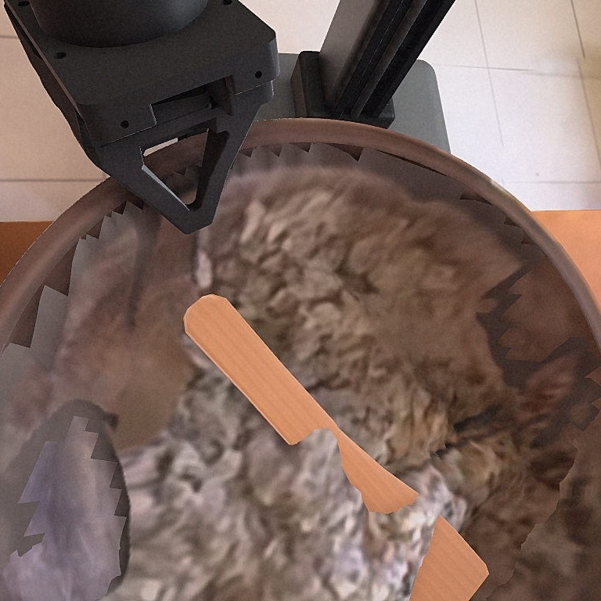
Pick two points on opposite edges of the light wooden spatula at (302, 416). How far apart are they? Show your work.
Physical size ≈ 14.6 cm
Edge pixels: (192, 305), (396, 512)
Size in the image = sqrt((396 - 192)^2 + (512 - 305)^2) = 291 px
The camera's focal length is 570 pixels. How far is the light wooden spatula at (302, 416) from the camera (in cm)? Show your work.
Distance from the camera = focal length * physical size / size in the image = 570 * 14.6 / 291 = 28.6 cm
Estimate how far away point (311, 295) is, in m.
0.310
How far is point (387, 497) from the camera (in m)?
0.291
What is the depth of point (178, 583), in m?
0.267
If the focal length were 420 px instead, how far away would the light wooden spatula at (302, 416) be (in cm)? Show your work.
Distance from the camera = focal length * physical size / size in the image = 420 * 14.6 / 291 = 21.1 cm
